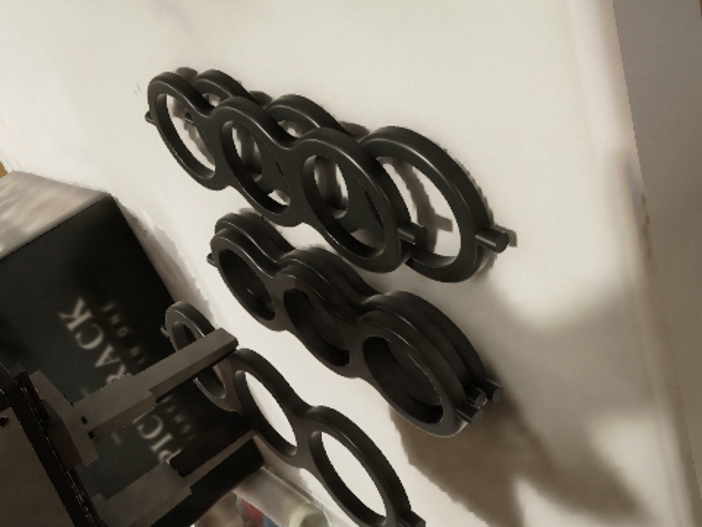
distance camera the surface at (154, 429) About 614 mm
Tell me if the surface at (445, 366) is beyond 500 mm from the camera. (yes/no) No
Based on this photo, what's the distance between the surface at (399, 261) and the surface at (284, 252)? About 101 mm
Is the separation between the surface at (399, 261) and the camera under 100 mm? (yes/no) No
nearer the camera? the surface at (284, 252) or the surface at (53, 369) The surface at (284, 252)
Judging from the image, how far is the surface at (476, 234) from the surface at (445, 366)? About 68 mm
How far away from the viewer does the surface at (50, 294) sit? About 545 mm
